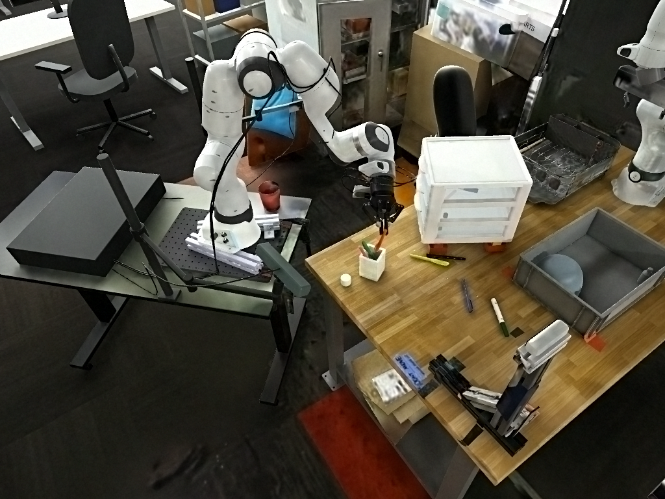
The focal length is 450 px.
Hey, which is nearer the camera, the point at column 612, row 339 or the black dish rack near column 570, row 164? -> the point at column 612, row 339
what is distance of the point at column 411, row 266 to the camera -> 1.6 metres
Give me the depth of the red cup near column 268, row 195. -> 1.7 metres
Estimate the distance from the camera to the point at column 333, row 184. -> 3.1 metres
